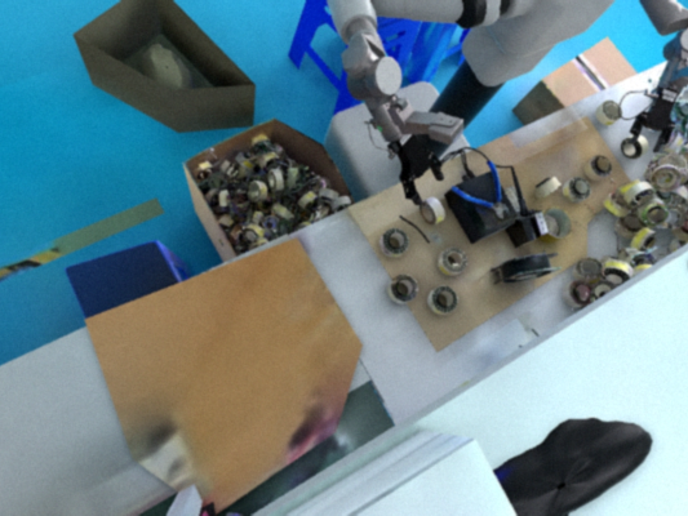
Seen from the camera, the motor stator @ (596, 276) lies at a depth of 1.35m.
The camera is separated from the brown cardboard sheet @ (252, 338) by 1.17m.
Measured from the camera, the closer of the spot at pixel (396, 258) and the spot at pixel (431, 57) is the spot at pixel (396, 258).
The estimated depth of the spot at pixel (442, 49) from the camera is 2.19m.
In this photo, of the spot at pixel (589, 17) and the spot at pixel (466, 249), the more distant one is the spot at pixel (466, 249).
